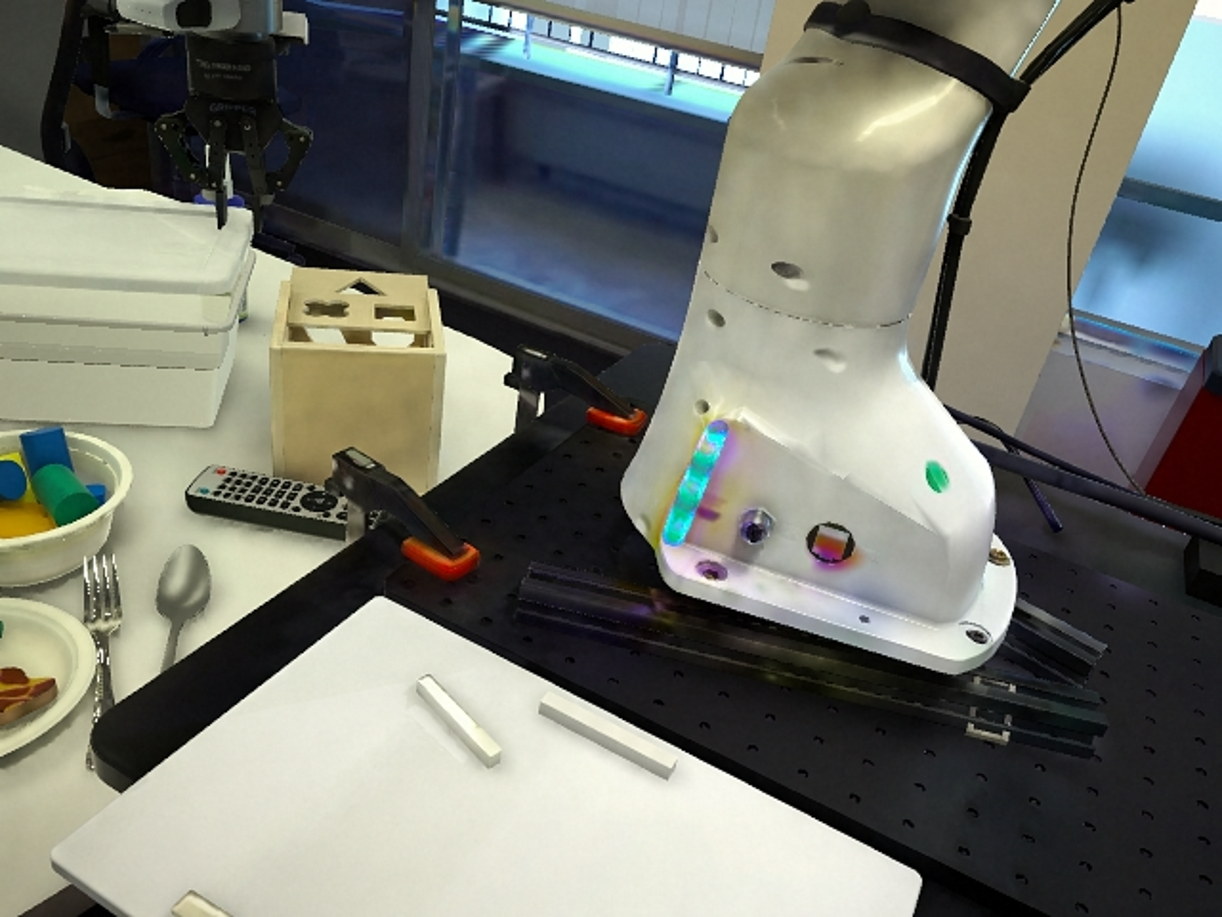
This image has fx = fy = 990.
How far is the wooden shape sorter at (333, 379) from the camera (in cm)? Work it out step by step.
True span: about 14.0 cm
Endpoints: (269, 375), (444, 387)
Span in pixels = sqrt((444 - 269)^2 + (387 - 375)^2) = 175 px
Depth = focal length * true span / span in pixels = 990 * 14.0 / 175 = 79.2 cm
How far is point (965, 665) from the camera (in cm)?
47.6
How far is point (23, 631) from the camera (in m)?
0.668
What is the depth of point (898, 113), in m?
0.420
